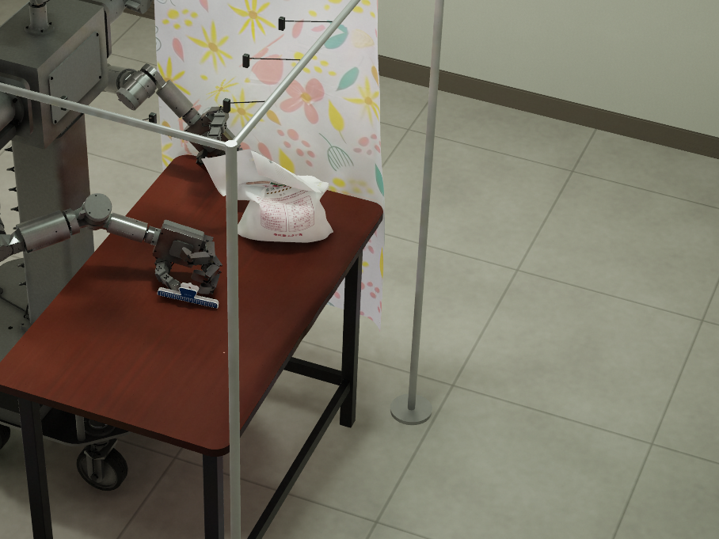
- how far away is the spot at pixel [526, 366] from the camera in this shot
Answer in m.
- 5.35 metres.
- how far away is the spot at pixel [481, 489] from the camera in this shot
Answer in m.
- 4.94 metres.
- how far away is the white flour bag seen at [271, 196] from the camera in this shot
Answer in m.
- 4.50 metres.
